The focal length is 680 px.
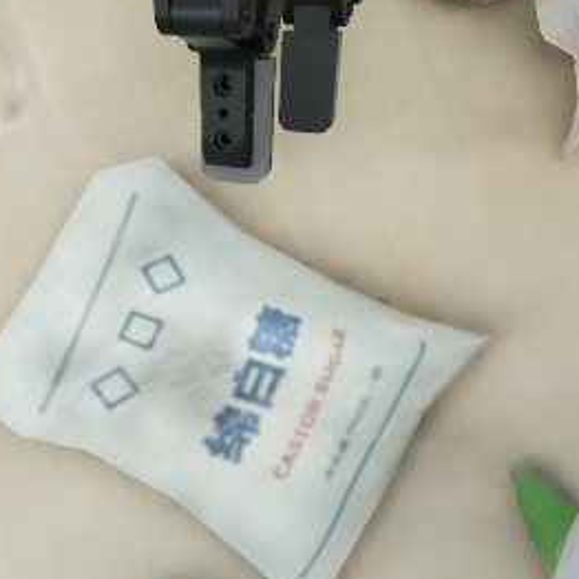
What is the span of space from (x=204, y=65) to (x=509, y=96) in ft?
0.64

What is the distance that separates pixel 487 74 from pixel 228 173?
0.600 feet

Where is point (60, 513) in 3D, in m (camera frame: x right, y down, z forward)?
(-0.107, 0.105, 0.302)

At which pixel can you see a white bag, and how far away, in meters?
[308,394], 0.283 meters

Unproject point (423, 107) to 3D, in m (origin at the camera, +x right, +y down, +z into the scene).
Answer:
(0.062, -0.087, 0.345)

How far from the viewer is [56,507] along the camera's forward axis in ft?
0.99

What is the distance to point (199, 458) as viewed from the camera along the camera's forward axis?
0.925 ft

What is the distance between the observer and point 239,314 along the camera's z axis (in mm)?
290

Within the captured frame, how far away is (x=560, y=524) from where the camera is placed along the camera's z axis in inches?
11.49

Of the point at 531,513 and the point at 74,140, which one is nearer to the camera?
the point at 531,513

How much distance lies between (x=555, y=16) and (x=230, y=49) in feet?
0.57

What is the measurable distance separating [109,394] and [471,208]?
18.7 centimetres

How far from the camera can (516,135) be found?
34.3 cm

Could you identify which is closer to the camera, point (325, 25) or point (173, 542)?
point (325, 25)

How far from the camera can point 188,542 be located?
0.30 metres

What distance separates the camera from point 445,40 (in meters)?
0.35

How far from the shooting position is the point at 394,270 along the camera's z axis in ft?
1.08

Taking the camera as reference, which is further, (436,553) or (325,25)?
(436,553)
